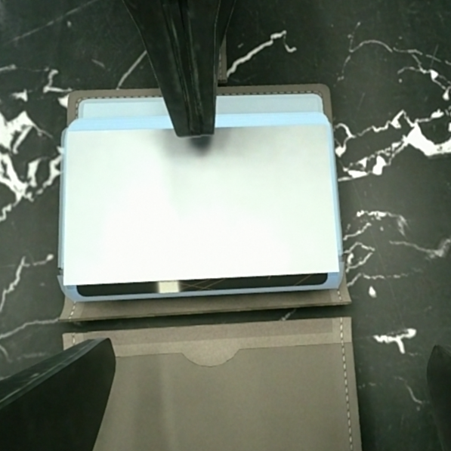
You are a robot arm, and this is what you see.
Seen from the wrist camera, the black card at (155,285) is offset from the fingertips by 3.9 cm to the left.
Straight-line range from the fingertips to the spot at (143,146): 8.7 cm.
Along where the gripper points, the separation between its tips and the black card at (155,285) is 3.2 cm.
The forward distance from the fingertips along the gripper's pointing direction to the spot at (27,266) is 4.9 cm.
The lateral offset of the spot at (27,266) from the gripper fingertips is 9.1 cm to the left.
